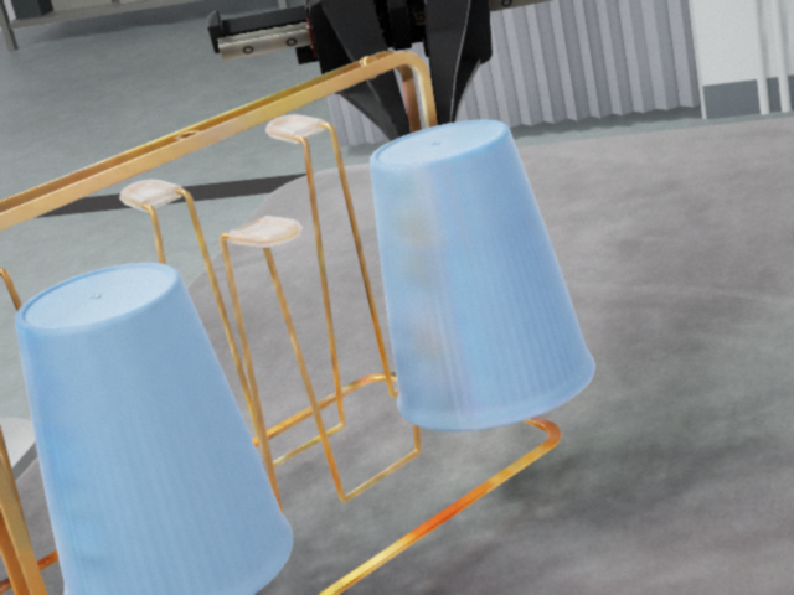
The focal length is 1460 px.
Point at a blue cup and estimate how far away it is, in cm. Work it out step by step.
Pixel: (464, 268)
Endpoints: (412, 132), (509, 424)
Size in the image = √((509 − 412)² + (424 − 132)²) = 308 px
Real size ≈ 12.3 cm
Distance = focal length × real size / size in the image = 1460 × 12.3 / 308 = 58.3 cm
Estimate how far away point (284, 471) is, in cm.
70.2
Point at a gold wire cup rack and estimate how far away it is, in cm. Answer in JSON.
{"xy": [288, 228], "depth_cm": 52.0}
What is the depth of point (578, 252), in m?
0.876
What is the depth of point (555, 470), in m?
0.653
